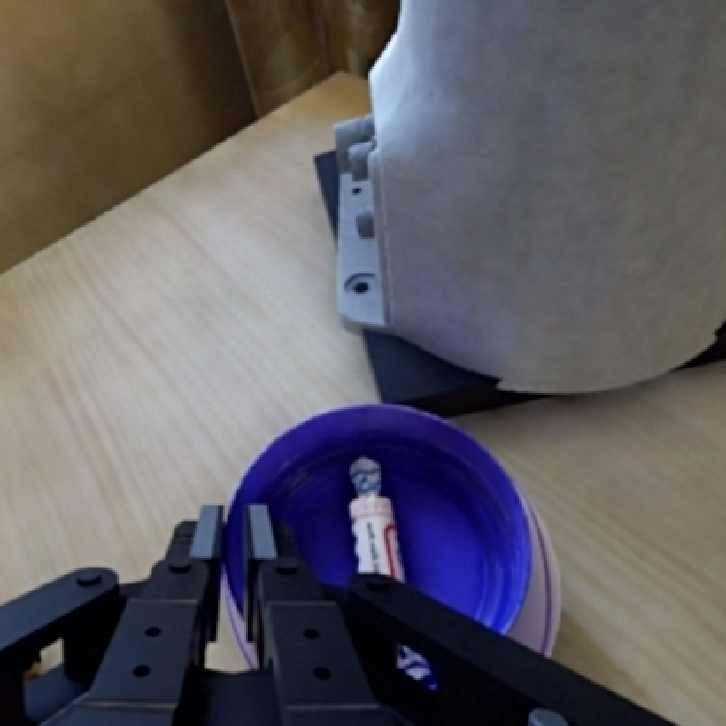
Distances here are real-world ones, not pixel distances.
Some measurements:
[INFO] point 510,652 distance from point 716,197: 15.1 centimetres.
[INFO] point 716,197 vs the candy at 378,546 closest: The candy at 378,546.
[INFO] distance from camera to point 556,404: 24.2 centimetres.
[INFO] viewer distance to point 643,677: 17.6 centimetres.
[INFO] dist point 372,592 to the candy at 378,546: 5.4 centimetres.
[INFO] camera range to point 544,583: 14.4 centimetres.
